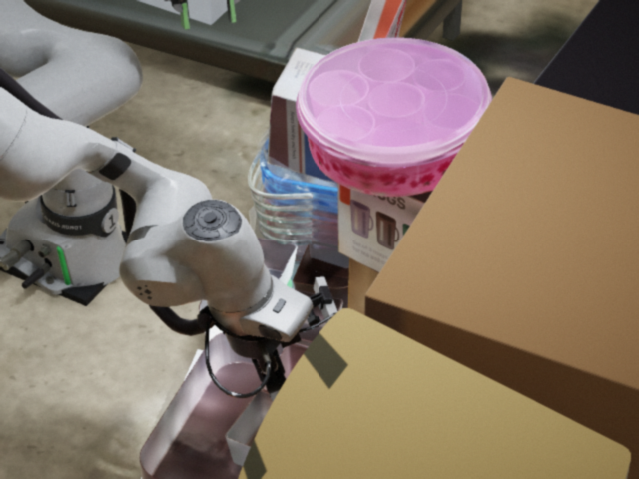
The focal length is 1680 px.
Range to the point at (x=361, y=305) in meters?
2.45
Depth to the point at (x=507, y=95), please. (Unit: meters)
2.17
Tell me: the point at (x=273, y=365) or the point at (x=295, y=164), which is nearer the camera?
point at (x=273, y=365)
